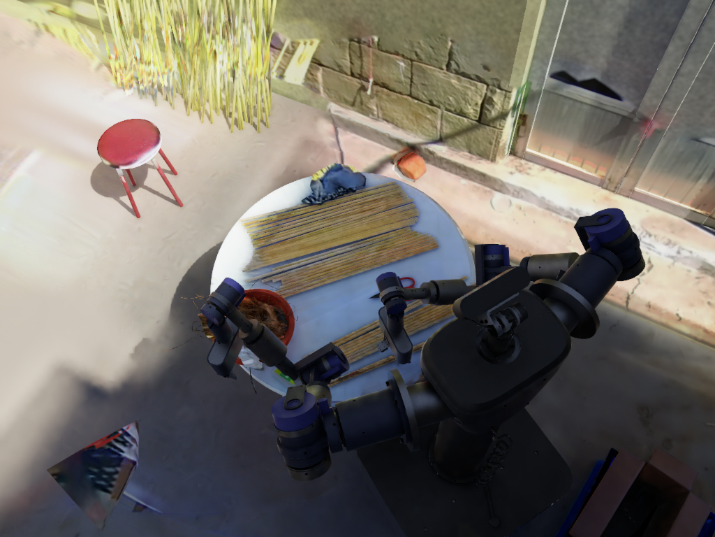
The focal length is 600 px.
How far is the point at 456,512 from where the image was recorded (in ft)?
6.28

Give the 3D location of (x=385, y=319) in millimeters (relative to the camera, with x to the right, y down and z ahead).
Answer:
(82, 149, 1737)

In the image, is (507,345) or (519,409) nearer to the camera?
(507,345)

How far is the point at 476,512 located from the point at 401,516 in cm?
23.9

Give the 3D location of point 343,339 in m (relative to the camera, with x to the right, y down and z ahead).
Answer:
(-0.046, 0.226, 1.908)

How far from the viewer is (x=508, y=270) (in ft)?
3.72

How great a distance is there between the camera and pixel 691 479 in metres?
2.00

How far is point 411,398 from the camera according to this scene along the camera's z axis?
1243 millimetres

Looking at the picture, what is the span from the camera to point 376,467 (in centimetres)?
199.9

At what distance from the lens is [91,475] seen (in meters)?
2.18

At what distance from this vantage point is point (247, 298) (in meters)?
1.89

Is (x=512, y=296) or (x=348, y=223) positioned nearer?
(x=512, y=296)

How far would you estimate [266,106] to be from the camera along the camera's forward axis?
329.8 cm

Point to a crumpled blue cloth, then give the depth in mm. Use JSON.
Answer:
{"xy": [336, 176], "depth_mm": 2196}

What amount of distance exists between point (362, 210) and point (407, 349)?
2.155 ft

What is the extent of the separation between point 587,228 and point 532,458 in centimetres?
92.1

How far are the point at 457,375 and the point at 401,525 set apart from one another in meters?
0.93

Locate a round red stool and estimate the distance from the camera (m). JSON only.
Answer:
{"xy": [135, 134], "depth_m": 2.842}

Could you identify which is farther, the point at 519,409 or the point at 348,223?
the point at 348,223
